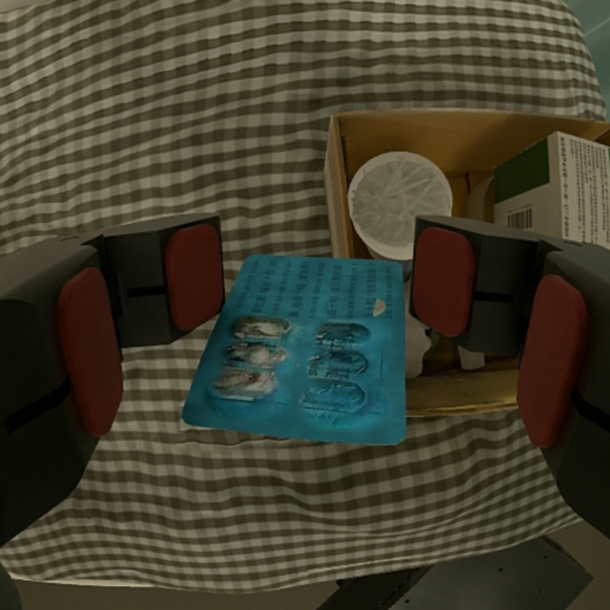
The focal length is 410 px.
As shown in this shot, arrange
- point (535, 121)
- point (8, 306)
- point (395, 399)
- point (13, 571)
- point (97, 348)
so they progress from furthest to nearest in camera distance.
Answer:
point (13, 571)
point (535, 121)
point (395, 399)
point (97, 348)
point (8, 306)

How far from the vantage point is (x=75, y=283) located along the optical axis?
71mm

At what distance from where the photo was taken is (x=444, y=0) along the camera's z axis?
28.2 centimetres

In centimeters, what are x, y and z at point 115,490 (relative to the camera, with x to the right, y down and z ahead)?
(-16.6, 15.5, 29.9)

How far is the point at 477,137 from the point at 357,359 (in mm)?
208

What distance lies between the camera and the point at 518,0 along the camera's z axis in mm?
283

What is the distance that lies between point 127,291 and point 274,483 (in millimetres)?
229

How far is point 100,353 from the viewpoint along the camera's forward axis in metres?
0.081

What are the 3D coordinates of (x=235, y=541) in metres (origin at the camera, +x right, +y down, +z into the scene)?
(-0.060, 0.193, 0.293)

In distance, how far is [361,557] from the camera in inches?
12.32

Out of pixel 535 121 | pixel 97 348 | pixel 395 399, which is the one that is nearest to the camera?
pixel 97 348

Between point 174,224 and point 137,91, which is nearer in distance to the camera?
point 174,224

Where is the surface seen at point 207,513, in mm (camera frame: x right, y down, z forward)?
(-80, 165, 291)

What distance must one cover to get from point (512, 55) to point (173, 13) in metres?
0.297

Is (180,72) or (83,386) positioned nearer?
(83,386)

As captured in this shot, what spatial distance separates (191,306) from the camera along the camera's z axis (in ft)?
0.442

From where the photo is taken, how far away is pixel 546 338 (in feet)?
0.241

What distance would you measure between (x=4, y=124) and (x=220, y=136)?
0.224 metres

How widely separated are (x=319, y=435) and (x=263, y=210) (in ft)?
0.817

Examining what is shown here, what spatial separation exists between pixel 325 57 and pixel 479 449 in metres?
0.353

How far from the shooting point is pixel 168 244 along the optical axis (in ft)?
0.403

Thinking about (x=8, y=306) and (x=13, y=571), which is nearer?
(x=8, y=306)

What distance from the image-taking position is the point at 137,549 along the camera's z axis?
299mm
